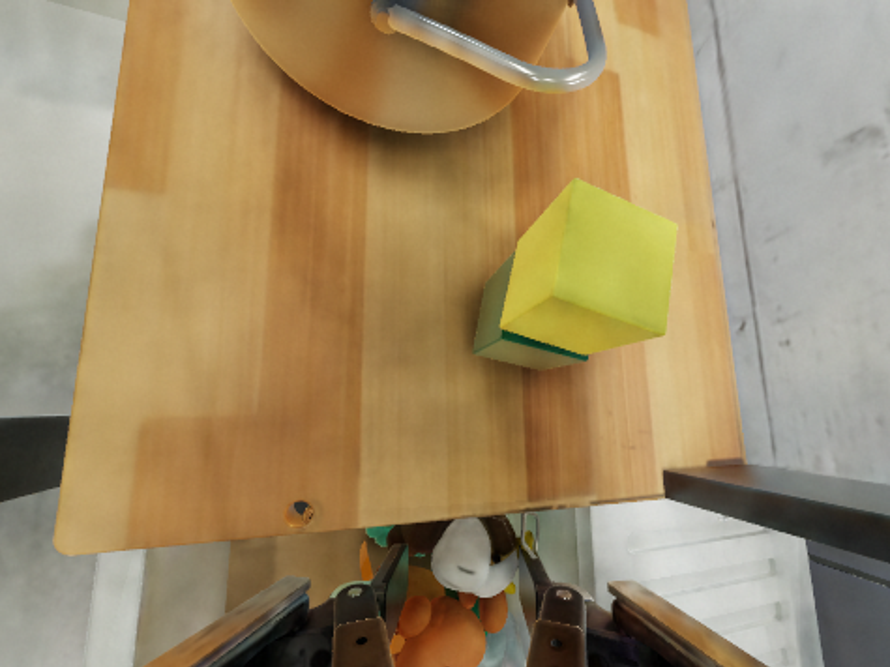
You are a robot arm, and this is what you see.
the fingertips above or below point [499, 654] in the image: Above.
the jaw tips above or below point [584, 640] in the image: Above.
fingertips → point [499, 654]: 76 mm.
